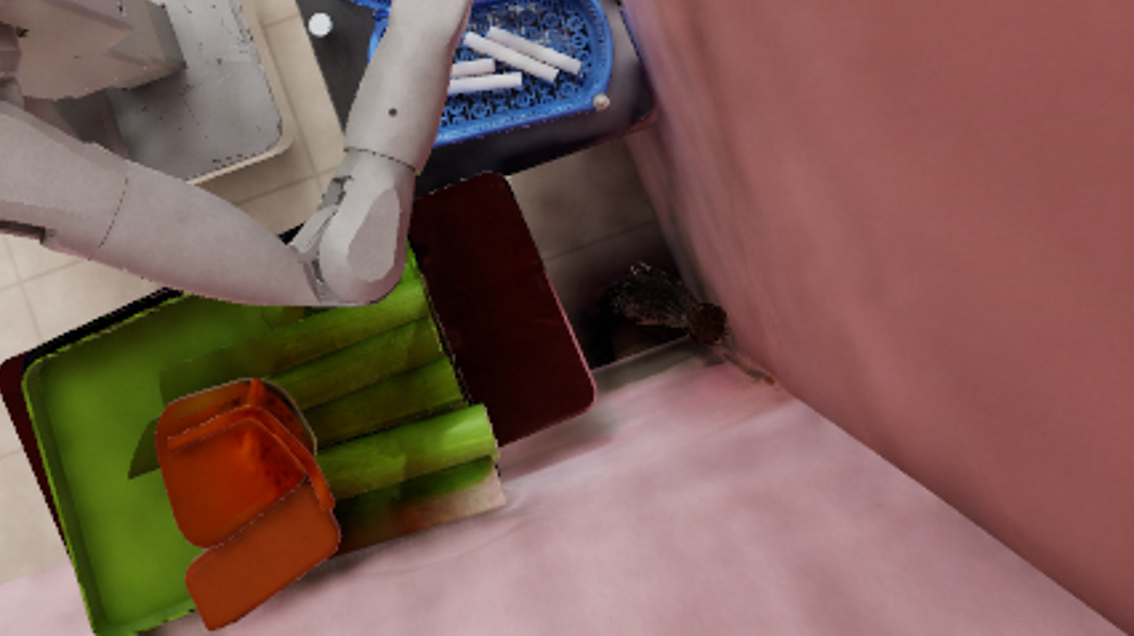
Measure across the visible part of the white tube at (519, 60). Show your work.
Physical size ≈ 13.8 cm
Opposite edges: (465, 37), (555, 76)
Size in pixels = √((555 - 465)² + (76 - 37)²) = 98 px
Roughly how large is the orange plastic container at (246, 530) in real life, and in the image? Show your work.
Physical size ≈ 27.7 cm
Opposite edges: (213, 388), (276, 595)
Size in pixels = √((276 - 213)² + (595 - 388)²) = 216 px
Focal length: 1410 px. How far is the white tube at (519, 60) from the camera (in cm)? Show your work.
Depth = focal length × physical size / size in pixels = 1410 × 13.8 / 98 = 198.6 cm
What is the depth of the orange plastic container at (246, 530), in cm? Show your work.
Depth = focal length × physical size / size in pixels = 1410 × 27.7 / 216 = 180.8 cm
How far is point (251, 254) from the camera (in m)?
1.527
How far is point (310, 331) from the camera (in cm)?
187.4
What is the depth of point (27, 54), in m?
1.648
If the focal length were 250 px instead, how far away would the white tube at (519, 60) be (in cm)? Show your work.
Depth = focal length × physical size / size in pixels = 250 × 13.8 / 98 = 35.2 cm
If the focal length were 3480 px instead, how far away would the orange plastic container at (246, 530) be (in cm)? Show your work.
Depth = focal length × physical size / size in pixels = 3480 × 27.7 / 216 = 446.3 cm
